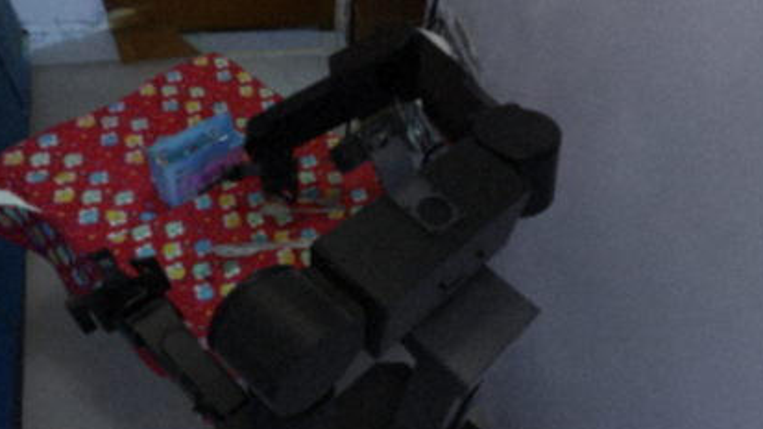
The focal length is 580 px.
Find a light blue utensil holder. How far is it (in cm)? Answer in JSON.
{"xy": [169, 187], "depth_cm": 119.4}
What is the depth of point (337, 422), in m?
1.553
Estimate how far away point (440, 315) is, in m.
0.724
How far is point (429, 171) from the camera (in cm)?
69.5
